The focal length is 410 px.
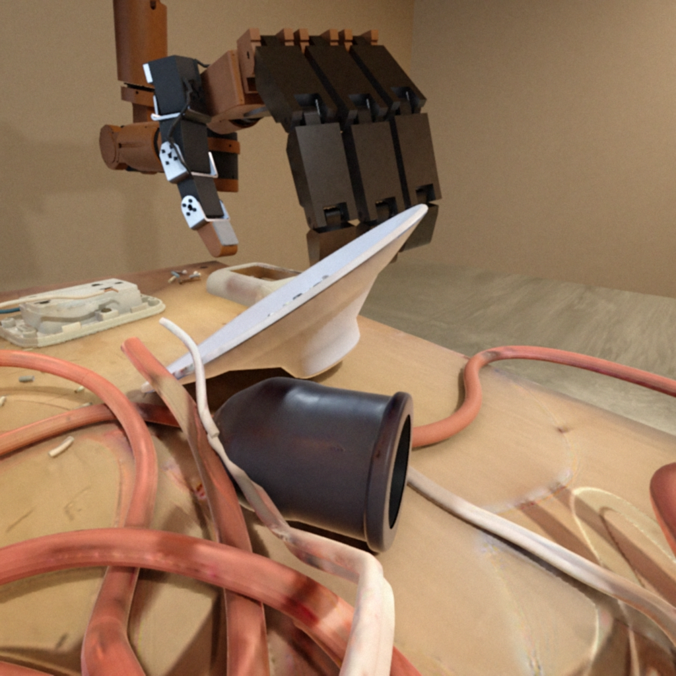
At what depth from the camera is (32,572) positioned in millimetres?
80

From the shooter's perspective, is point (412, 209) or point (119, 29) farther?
point (119, 29)

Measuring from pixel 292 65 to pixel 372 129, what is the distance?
67 millimetres

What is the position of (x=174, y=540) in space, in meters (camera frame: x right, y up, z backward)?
(-0.033, -0.041, -0.082)

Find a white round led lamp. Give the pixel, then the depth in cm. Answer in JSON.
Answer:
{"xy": [268, 330], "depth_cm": 12.8}

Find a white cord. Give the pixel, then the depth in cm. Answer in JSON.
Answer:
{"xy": [364, 655], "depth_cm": 3.8}

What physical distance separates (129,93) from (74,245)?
59.12 inches

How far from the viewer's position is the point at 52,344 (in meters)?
0.245

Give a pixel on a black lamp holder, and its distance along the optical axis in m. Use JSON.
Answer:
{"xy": [364, 462], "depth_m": 0.095}

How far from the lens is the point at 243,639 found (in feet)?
0.233

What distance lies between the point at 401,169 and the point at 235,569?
281 millimetres

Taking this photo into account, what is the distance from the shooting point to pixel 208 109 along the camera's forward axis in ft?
1.229

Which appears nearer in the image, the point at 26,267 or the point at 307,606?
the point at 307,606

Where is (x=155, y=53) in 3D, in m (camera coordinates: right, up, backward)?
(-0.307, 0.479, -0.683)

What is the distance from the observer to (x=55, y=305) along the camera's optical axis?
25.5cm

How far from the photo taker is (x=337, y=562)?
0.219 feet

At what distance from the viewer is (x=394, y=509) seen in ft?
0.382

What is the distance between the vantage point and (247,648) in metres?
0.069

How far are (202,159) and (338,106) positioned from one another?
164 millimetres

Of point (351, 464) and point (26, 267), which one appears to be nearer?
point (351, 464)
